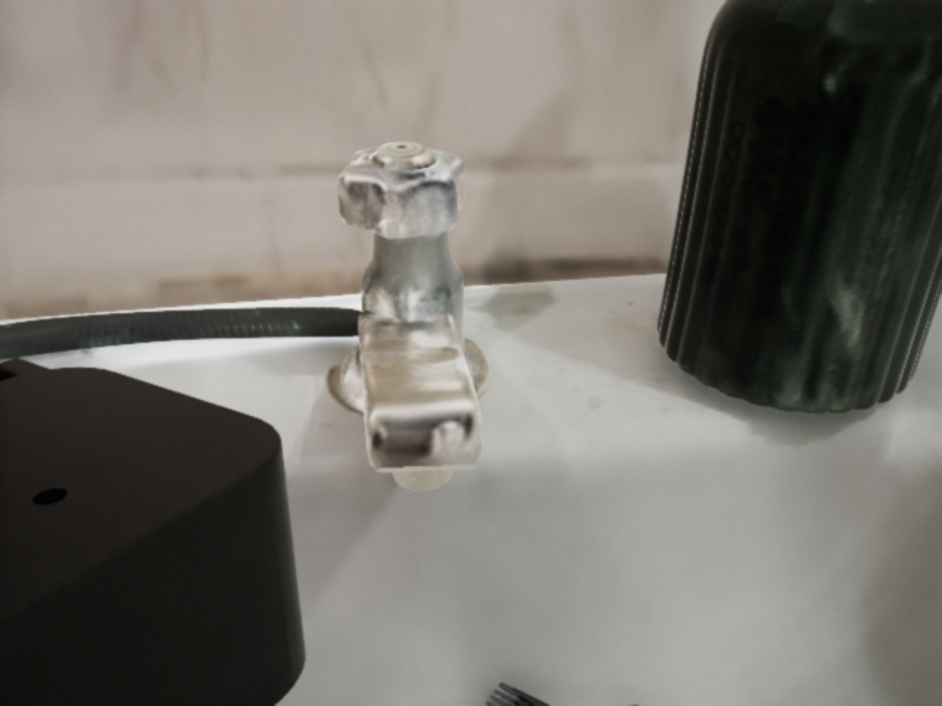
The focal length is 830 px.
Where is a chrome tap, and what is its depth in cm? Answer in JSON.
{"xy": [401, 400], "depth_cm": 17.3}
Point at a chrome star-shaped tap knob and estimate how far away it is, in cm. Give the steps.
Location: (409, 172)
Opposite edges: (337, 190), (466, 190)
Size in pixels = 466 - 337 = 129 px
Actual size ≈ 3.5 cm
Depth = focal length · actual size / size in pixels = 830 · 3.5 / 129 = 22.5 cm
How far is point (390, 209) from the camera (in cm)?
20.7
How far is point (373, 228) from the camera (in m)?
0.215
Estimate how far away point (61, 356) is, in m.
0.262
